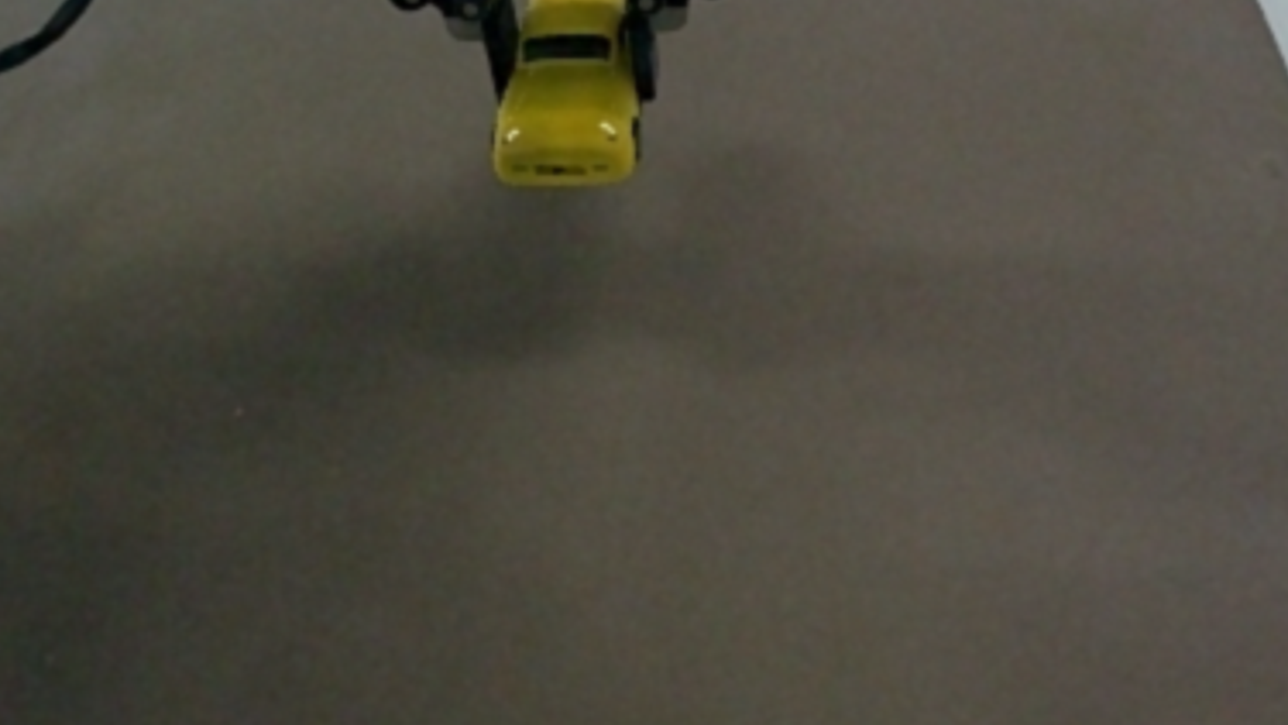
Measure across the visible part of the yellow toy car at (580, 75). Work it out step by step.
Real span: about 3.9 cm
Edge pixels: (511, 75), (631, 75)
Span in pixels = 631 - 511 = 120 px
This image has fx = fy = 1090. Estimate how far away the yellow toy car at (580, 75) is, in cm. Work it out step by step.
Depth = focal length * real span / span in pixels = 1090 * 3.9 / 120 = 35.4 cm
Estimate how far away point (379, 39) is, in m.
0.486
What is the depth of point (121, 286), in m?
0.381
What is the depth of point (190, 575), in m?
0.302
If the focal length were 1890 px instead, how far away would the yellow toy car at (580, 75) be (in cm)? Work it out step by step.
Depth = focal length * real span / span in pixels = 1890 * 3.9 / 120 = 61.4 cm
